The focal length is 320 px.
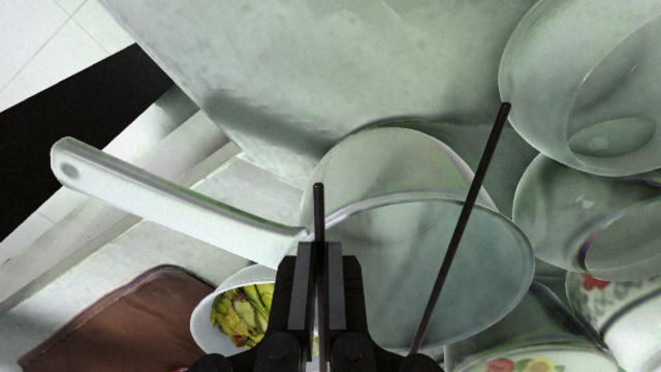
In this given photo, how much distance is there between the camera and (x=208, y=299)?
0.906 feet

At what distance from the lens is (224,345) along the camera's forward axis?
0.346m

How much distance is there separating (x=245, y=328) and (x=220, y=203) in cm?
18.5

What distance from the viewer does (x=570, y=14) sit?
0.514ft

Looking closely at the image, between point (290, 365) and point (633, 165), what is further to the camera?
point (633, 165)

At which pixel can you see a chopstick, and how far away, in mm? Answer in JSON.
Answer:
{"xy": [479, 178], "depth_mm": 143}

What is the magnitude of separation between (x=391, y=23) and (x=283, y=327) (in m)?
0.188

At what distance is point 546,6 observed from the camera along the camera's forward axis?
17.3cm

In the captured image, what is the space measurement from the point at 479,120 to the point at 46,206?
66.77 inches

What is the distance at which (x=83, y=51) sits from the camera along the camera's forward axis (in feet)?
3.186

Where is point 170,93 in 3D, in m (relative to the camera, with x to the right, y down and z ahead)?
(-0.520, -0.301, 1.051)

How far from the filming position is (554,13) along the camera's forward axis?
165 mm

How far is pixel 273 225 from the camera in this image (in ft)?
0.569

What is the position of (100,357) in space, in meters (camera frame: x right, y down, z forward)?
(-0.325, 0.241, 0.455)

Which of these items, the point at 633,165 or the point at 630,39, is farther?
the point at 630,39

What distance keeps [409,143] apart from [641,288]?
0.240 m

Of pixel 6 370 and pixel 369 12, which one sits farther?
pixel 6 370

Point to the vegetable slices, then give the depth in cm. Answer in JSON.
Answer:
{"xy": [240, 332], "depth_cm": 30.8}

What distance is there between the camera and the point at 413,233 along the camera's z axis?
311 millimetres
